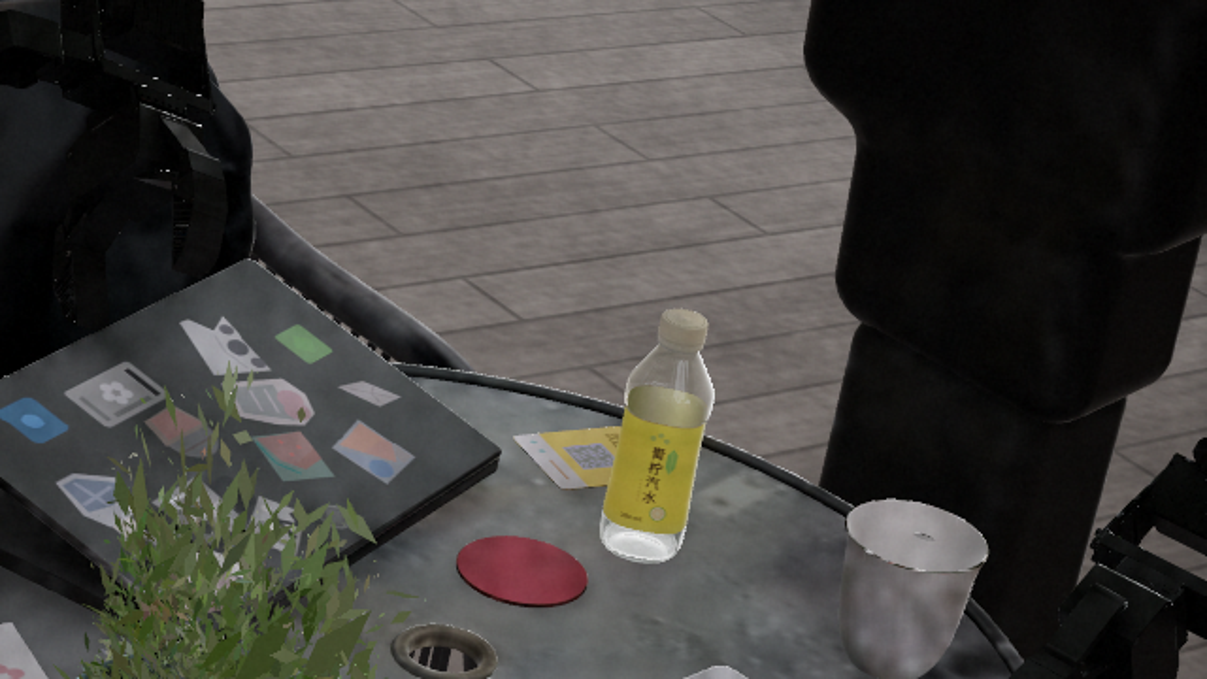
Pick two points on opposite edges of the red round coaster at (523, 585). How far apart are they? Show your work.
True size ≈ 8.9 cm
Opposite edges: (456, 571), (586, 571)
Size in pixels = 586 - 456 = 130 px
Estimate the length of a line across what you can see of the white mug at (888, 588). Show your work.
True size ≈ 8.1 cm
Opposite edges: (841, 585), (969, 595)
Size in pixels = sqrt((969 - 841)^2 + (595 - 585)^2) = 128 px
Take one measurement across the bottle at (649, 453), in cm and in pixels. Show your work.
True size ≈ 5.4 cm
Opposite edges: (616, 446), (697, 463)
Size in pixels = sqrt((697 - 616)^2 + (463 - 446)^2) = 83 px
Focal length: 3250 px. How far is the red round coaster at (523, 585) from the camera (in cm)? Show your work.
Distance = focal length * true size / size in pixels = 3250 * 8.9 / 130 = 222.5 cm
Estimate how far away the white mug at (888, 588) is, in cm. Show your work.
Distance = focal length * true size / size in pixels = 3250 * 8.1 / 128 = 205.7 cm
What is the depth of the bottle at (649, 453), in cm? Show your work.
Distance = focal length * true size / size in pixels = 3250 * 5.4 / 83 = 211.4 cm
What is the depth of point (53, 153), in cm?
238.0
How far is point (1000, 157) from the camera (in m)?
2.179
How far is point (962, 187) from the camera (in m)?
2.230
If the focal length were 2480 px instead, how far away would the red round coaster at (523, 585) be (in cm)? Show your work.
Distance = focal length * true size / size in pixels = 2480 * 8.9 / 130 = 169.8 cm
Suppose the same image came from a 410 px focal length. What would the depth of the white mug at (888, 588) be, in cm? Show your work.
Distance = focal length * true size / size in pixels = 410 * 8.1 / 128 = 25.9 cm
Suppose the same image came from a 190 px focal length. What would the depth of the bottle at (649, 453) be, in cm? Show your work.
Distance = focal length * true size / size in pixels = 190 * 5.4 / 83 = 12.4 cm
